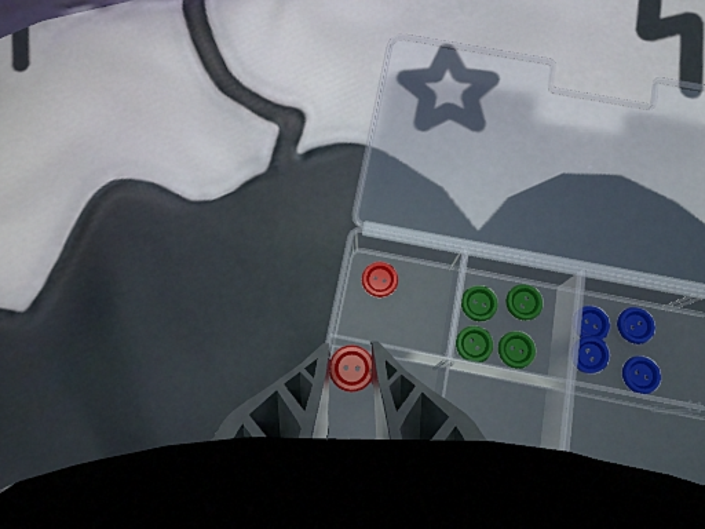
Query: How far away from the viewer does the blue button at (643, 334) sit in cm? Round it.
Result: 18 centimeters
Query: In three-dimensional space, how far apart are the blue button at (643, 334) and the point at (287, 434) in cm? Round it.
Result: 12 centimeters
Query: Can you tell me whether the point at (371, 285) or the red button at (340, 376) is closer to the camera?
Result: the red button at (340, 376)
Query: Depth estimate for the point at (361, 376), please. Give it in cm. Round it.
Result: 15 centimeters
